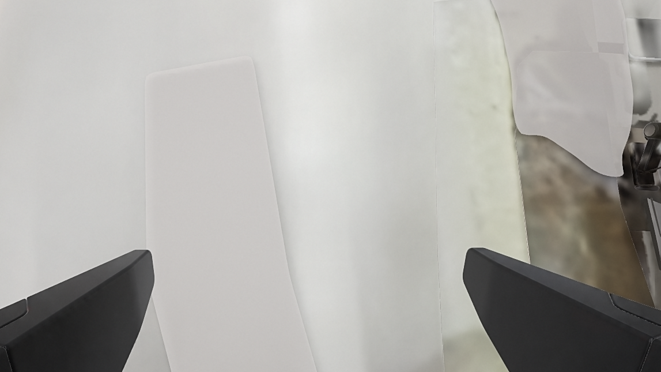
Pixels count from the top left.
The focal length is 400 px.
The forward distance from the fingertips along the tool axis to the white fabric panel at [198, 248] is 3.7 inches.
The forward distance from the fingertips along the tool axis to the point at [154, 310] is 3.1 inches.
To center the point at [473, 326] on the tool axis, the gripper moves 3.7 inches to the right and 3.1 inches down.
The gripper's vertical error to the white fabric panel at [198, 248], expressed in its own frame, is 1.6 inches down.
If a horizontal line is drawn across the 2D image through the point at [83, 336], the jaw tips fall above it.
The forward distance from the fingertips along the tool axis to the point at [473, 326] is 3.0 inches.
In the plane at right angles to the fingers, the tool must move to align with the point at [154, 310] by 2.9 inches to the left and 2.7 inches down.
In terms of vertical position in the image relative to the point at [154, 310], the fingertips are further up.
